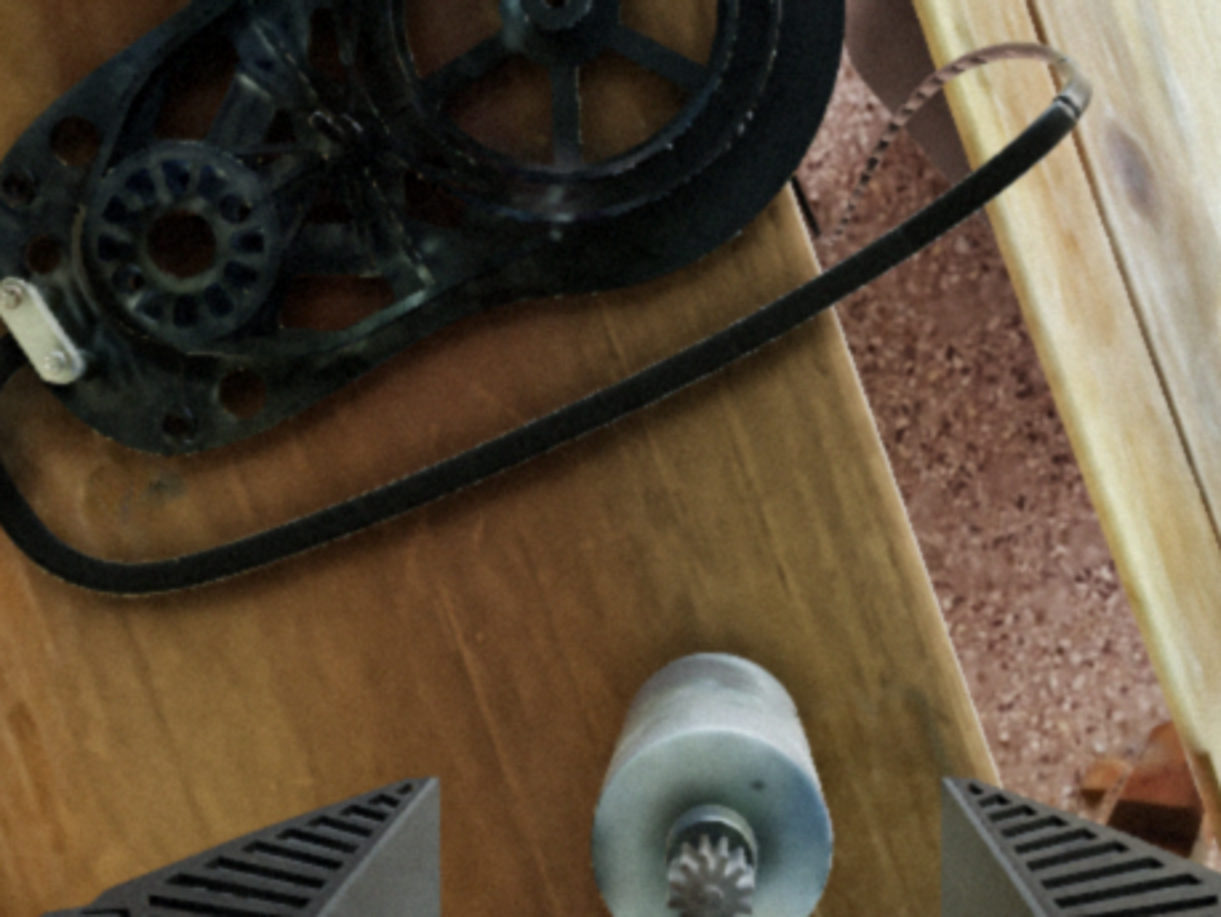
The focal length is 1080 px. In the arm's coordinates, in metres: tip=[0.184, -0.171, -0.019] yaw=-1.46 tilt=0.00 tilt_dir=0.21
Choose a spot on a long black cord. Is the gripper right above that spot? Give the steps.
Long black cord: at (681, 369)
Going straight down, the gripper lands at: (697, 740)
Offset right in the picture ≈ -0.004 m
Offset up in the picture ≈ 0.075 m
Picture right, in the arm's axes = (cos(yaw), sin(yaw)) = (cos(-1.46), sin(-1.46)) = (0.111, -0.994)
Picture up, in the arm's axes = (-sin(yaw), cos(yaw)) = (0.994, 0.111)
Move = offset right * picture right + offset up * picture up = -0.004 * (0.111, -0.994) + 0.075 * (0.994, 0.111) = (0.074, 0.012) m
Goal = tip + move = (0.184, -0.171) + (0.074, 0.012) = (0.258, -0.159) m
Distance to move = sqrt(0.074^2 + 0.012^2) = 0.075 m
Lined up (within 0.02 m)? 0.075 >= 0.02, so no
